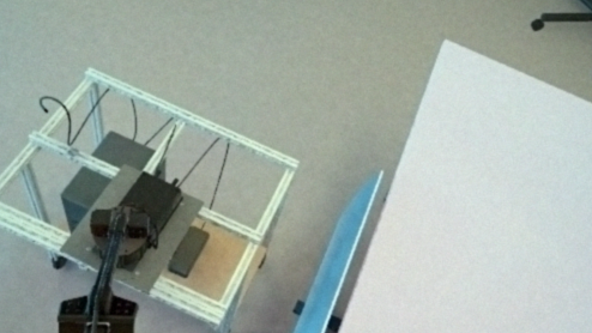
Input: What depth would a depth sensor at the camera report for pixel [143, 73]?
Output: About 2.19 metres.
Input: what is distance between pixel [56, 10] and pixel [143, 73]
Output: About 0.44 metres.
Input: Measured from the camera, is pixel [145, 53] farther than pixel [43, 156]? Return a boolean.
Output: True
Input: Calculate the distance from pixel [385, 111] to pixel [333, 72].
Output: About 0.26 metres.
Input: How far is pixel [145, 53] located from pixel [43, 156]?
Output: About 0.56 metres.
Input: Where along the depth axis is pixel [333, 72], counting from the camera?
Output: About 2.38 metres.
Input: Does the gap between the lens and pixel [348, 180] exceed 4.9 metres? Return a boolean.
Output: False
